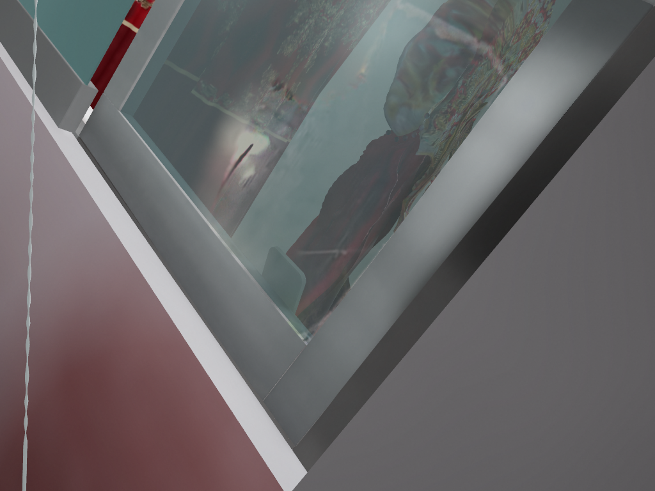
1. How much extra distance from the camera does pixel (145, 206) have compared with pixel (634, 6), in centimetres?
38.9
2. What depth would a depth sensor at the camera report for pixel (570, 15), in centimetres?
59.1
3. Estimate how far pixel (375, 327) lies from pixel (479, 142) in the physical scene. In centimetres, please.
23.9
